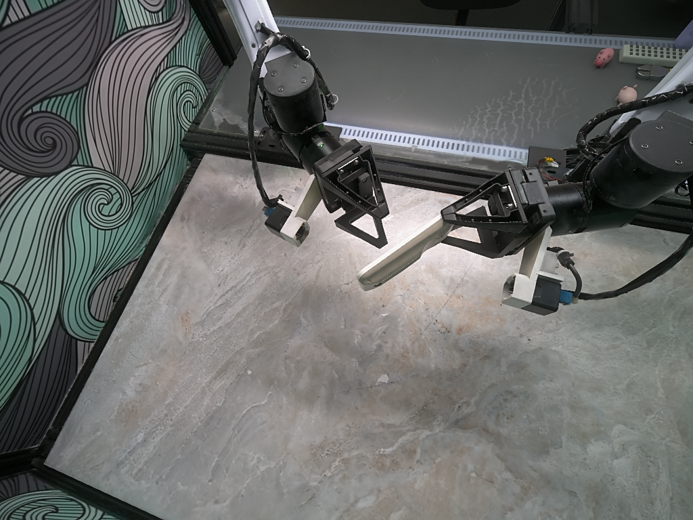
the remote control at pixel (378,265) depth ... 33 centimetres
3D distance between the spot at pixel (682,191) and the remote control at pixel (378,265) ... 68 centimetres
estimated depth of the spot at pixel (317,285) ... 60 centimetres
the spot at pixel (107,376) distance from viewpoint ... 59 centimetres
